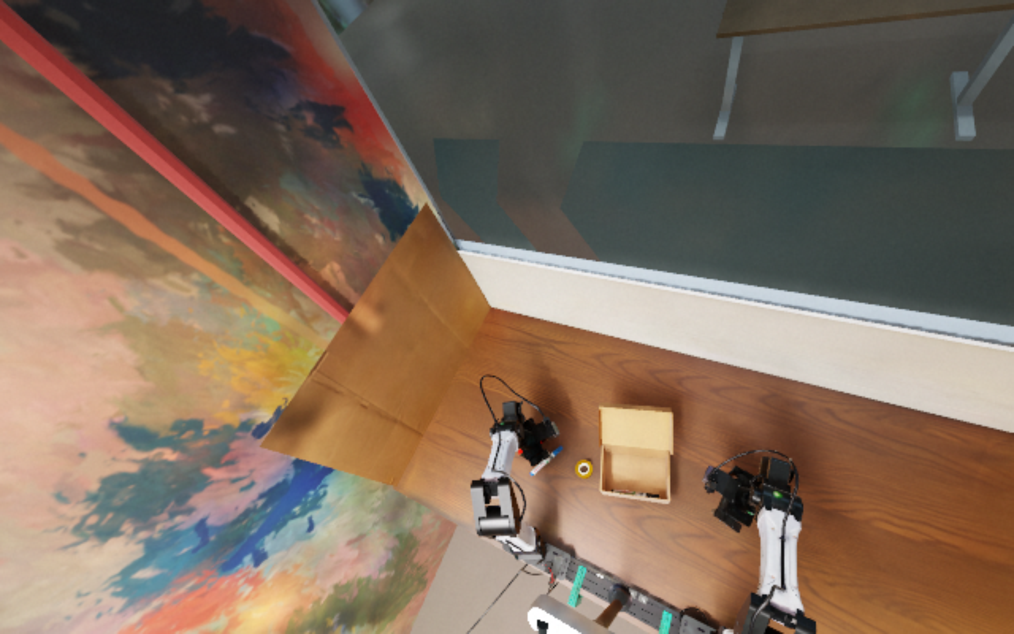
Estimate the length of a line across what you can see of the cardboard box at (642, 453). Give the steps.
Physical size: about 22.4 cm
Edges: (602, 453), (673, 453)
Size in pixels = 673 - 602 = 71 px
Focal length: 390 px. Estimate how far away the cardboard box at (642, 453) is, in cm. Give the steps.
Distance from the camera = focal length * physical size / size in pixels = 390 * 22.4 / 71 = 123.0 cm
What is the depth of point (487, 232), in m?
1.335
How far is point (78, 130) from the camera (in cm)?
59.7
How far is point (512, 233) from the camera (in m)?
1.282
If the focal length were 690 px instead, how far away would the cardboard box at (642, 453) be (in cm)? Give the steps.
Distance from the camera = focal length * physical size / size in pixels = 690 * 22.4 / 71 = 217.7 cm
